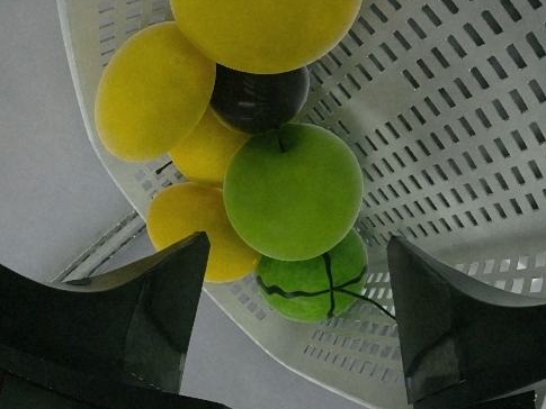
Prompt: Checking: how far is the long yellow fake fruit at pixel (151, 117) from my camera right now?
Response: From the viewpoint of this photo, the long yellow fake fruit at pixel (151, 117) is 11.3cm away.

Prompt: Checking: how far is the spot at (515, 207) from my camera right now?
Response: From the viewpoint of this photo, the spot at (515, 207) is 14.0cm away.

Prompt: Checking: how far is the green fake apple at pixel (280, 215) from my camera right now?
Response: From the viewpoint of this photo, the green fake apple at pixel (280, 215) is 15.6cm away.

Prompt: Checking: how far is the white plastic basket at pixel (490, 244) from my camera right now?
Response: From the viewpoint of this photo, the white plastic basket at pixel (490, 244) is 15.6cm away.

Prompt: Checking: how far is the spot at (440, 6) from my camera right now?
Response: From the viewpoint of this photo, the spot at (440, 6) is 10.2cm away.

